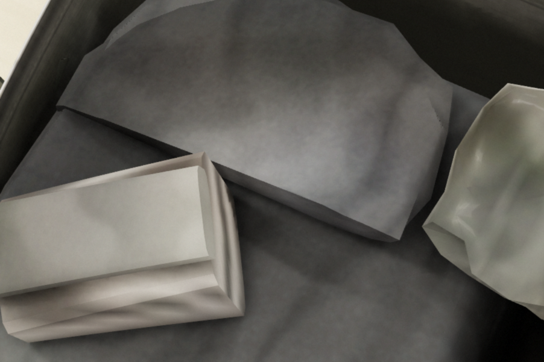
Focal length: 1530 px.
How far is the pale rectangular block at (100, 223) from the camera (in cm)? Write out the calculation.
Real size ~ 4.1 cm
Opposite edges: (94, 185), (110, 276)
Size in the image = sqrt((110 - 94)**2 + (276 - 185)**2) = 92 px
Distance from the camera = focal length * real size / size in the image = 1530 * 4.1 / 92 = 68.2 cm
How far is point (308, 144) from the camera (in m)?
0.701
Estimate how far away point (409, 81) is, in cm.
71.1
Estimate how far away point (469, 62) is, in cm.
89.5
